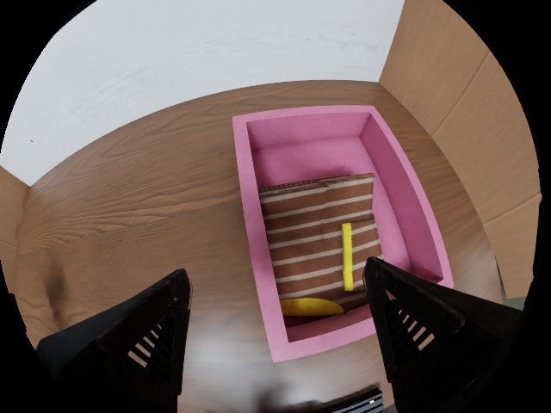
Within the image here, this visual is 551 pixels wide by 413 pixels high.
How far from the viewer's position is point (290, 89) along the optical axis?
18.07 inches

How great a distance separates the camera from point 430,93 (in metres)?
0.338

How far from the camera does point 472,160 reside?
29.7cm

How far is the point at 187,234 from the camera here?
307 millimetres

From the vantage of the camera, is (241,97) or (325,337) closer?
(325,337)

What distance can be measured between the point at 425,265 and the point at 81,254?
2.309ft

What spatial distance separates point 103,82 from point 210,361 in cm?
66.6

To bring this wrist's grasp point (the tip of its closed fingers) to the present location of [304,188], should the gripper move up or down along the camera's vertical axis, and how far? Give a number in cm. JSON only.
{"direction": "up", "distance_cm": 5.8}

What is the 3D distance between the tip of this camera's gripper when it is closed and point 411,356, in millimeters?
76

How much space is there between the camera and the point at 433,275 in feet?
0.714

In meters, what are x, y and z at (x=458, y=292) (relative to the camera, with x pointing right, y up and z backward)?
(0.059, -0.028, -0.038)

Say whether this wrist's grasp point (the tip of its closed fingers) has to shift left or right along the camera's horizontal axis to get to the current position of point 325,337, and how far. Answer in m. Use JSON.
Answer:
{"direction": "right", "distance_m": 0.055}

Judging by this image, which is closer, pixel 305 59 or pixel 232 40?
pixel 232 40

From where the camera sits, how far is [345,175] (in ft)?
1.133

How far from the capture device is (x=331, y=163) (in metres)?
0.356

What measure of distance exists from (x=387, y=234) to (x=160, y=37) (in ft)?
2.056

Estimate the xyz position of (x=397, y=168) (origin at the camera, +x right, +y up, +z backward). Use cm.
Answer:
(21.0, 6.6, -28.3)

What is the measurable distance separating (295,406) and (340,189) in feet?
1.176

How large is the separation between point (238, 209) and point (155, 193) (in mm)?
182

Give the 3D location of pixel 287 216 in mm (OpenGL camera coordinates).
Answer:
(17, -14, -267)

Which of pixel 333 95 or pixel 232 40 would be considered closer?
pixel 232 40

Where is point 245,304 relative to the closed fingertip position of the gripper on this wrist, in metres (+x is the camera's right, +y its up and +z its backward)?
(-0.046, -0.114, -0.177)

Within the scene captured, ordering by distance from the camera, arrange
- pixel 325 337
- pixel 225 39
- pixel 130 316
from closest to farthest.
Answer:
pixel 130 316
pixel 325 337
pixel 225 39

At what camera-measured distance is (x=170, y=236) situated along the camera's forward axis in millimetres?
305

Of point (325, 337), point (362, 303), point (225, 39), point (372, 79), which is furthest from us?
point (372, 79)

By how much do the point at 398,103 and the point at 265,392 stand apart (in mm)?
775

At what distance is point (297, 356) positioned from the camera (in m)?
0.170
